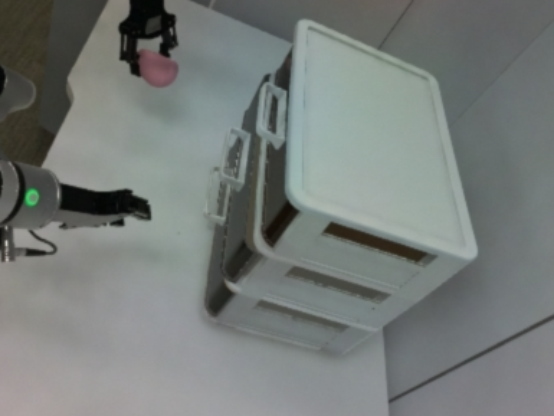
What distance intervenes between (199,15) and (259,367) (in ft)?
2.56

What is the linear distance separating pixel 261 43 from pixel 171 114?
350 millimetres

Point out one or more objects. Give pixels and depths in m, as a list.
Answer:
- white drawer cabinet (376, 222): 0.557 m
- pink peach (150, 66): 0.751 m

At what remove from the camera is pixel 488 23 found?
2.843 ft

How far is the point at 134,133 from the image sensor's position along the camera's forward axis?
878 millimetres

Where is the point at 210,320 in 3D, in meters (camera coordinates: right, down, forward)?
(-0.093, 0.156, 0.735)

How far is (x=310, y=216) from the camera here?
539 mm

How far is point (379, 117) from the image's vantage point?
0.68 m

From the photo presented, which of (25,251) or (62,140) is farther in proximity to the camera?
(62,140)

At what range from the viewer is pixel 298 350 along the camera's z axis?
30.58 inches

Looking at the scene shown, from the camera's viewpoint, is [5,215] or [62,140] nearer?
[5,215]

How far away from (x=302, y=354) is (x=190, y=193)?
0.31 m

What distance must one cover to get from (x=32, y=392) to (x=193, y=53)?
0.70 metres

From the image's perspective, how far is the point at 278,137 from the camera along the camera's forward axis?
2.056 feet

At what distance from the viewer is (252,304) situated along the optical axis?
0.69 meters

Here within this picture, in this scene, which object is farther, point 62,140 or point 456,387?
point 62,140

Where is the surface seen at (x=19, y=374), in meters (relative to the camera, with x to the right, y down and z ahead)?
(-0.297, 0.192, 0.606)

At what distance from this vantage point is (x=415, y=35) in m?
1.09
